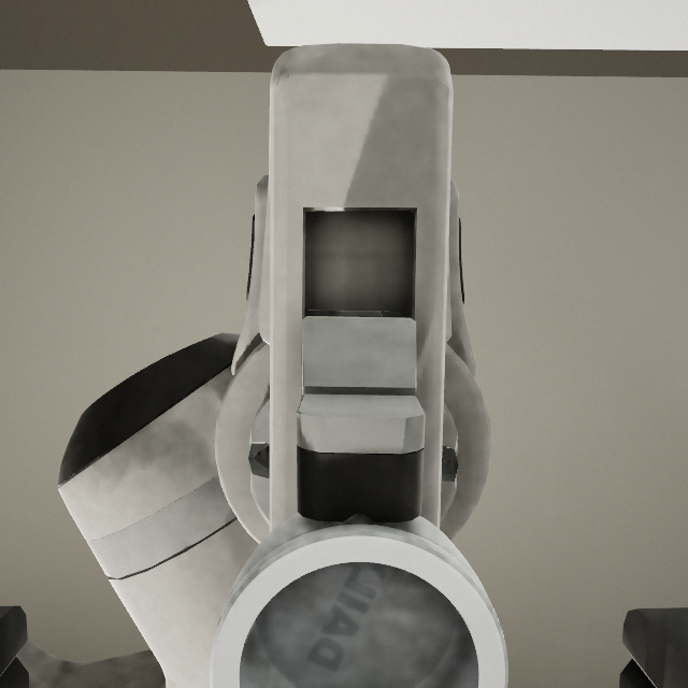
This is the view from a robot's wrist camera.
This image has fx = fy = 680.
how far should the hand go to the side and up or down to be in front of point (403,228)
1.6 cm to the right, then 5.9 cm up
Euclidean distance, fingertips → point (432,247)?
7.7 cm
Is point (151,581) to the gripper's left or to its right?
left
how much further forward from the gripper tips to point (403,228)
5.7 cm
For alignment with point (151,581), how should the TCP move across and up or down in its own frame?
7.0 cm to the left, then 7.4 cm down
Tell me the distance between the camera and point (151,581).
27.4 cm
